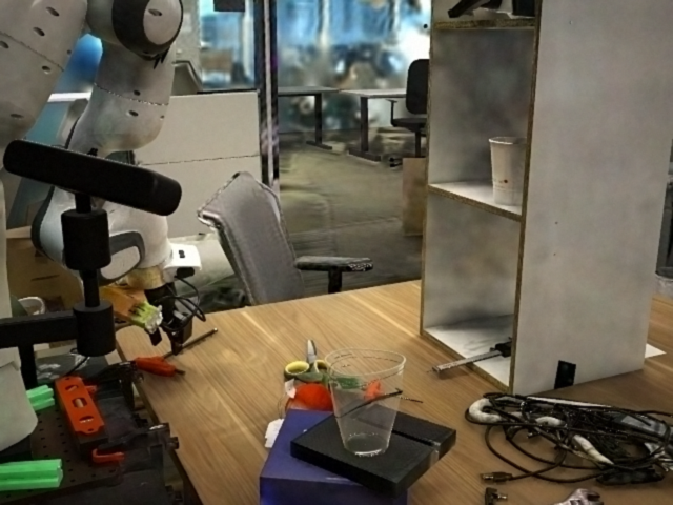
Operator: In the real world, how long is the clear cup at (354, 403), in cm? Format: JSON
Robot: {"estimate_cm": 13.0}
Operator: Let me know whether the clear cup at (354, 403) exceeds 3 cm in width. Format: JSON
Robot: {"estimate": true}
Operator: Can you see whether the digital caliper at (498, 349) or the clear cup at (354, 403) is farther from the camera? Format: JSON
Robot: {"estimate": "digital caliper"}
